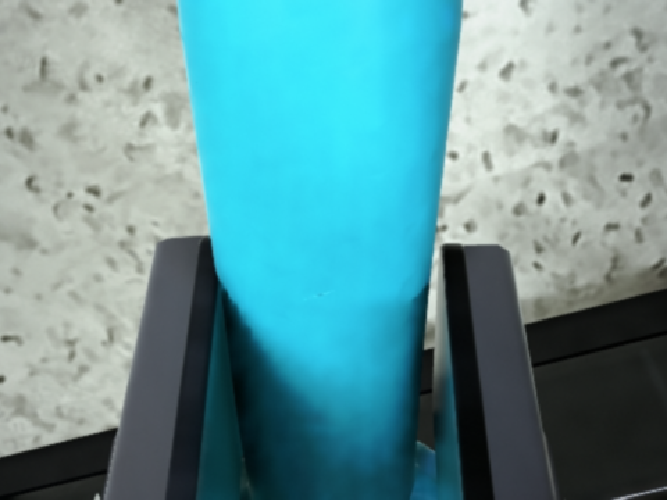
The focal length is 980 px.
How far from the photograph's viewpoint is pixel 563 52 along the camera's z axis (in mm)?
167

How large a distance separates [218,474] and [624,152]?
0.405ft

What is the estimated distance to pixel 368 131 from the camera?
0.226ft

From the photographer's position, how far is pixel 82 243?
0.185 meters

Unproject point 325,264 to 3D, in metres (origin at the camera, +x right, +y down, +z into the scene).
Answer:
(-0.001, 0.001, 0.075)

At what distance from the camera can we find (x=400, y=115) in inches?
2.72

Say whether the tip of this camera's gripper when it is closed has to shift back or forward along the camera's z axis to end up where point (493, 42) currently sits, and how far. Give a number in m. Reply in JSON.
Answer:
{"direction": "forward", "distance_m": 0.074}

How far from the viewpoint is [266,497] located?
9.2 cm

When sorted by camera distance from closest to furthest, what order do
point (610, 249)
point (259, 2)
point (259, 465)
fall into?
point (259, 2) < point (259, 465) < point (610, 249)

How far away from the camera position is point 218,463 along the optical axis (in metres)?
0.076

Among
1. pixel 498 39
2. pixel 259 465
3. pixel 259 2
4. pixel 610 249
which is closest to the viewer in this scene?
pixel 259 2

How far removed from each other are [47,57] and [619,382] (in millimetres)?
114

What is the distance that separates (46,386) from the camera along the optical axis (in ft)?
0.663

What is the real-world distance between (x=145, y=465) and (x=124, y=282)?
12.7 cm

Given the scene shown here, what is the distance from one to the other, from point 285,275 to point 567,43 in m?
0.107

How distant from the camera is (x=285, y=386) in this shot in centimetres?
8.3

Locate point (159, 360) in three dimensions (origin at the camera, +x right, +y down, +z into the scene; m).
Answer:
(-0.013, 0.008, 0.074)

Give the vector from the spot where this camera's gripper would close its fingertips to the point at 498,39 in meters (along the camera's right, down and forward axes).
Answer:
(0.028, -0.043, 0.074)

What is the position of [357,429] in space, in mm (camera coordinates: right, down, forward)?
(2, 16, 85)

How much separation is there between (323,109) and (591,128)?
0.117m

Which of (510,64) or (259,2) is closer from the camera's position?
(259,2)

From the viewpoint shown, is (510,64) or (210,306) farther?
(510,64)

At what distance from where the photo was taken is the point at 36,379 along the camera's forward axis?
20.1 centimetres

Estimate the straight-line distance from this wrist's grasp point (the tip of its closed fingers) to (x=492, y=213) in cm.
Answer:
9.7

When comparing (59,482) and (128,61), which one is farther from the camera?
(59,482)

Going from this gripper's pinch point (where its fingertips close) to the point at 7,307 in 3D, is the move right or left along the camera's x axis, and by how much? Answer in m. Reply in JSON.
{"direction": "left", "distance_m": 0.064}
